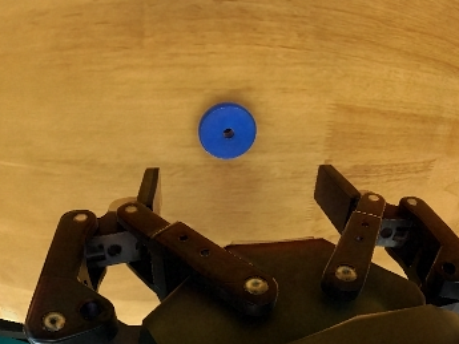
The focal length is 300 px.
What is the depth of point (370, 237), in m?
0.084
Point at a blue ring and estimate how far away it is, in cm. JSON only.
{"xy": [244, 125], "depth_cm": 19.3}
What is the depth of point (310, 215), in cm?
23.9
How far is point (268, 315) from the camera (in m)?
0.066
